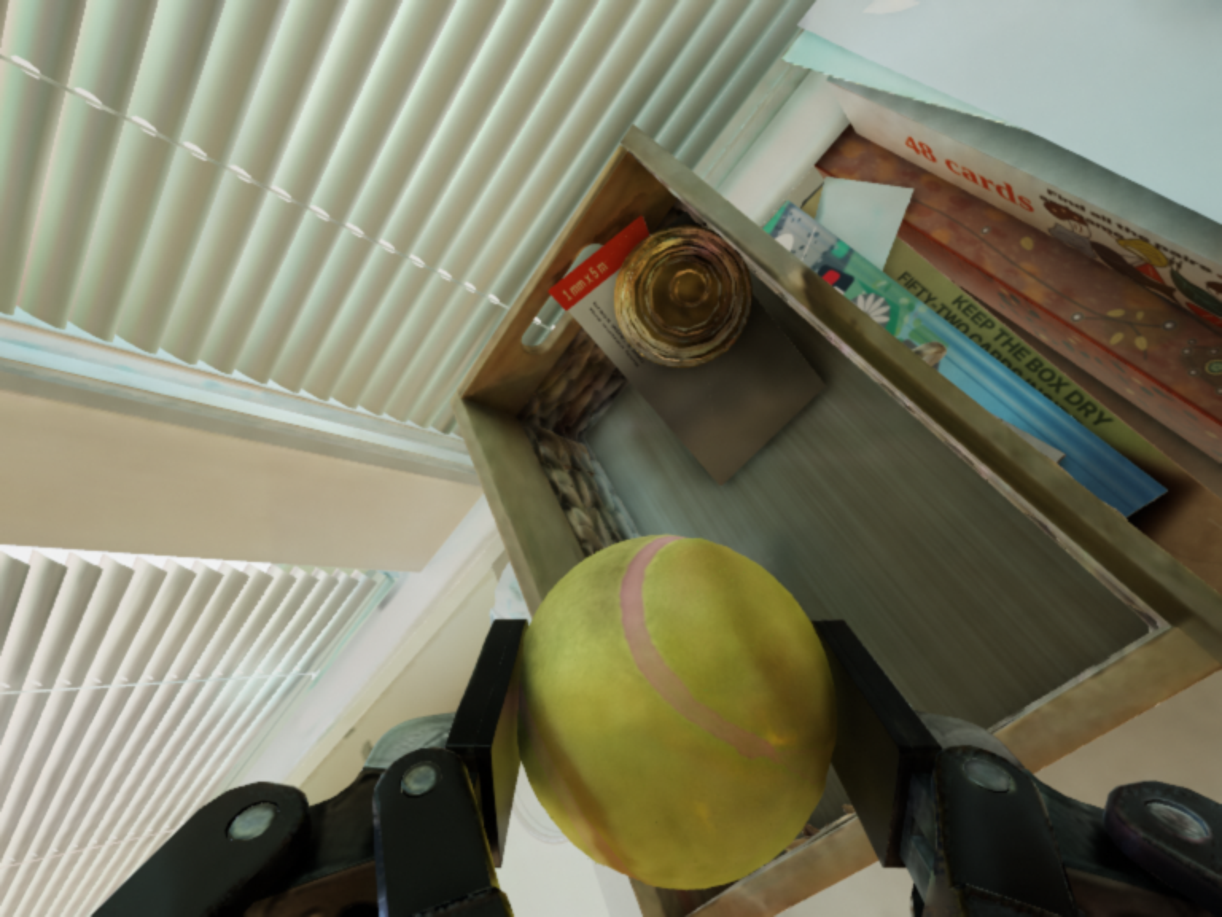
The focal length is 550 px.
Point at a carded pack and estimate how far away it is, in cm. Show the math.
Position in the image: (747, 381)
Edge pixels: (612, 238), (781, 428)
Size in the image = √((781 − 612)² + (428 − 238)²) = 254 px
Physical size ≈ 14.0 cm
Depth = focal length × physical size ÷ size in the image = 550 × 14.0 ÷ 254 = 30.3 cm
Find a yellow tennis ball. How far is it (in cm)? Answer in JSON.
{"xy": [680, 741], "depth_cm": 8.2}
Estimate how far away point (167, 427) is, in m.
0.339
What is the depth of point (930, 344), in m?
0.213
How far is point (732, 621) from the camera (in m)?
0.091
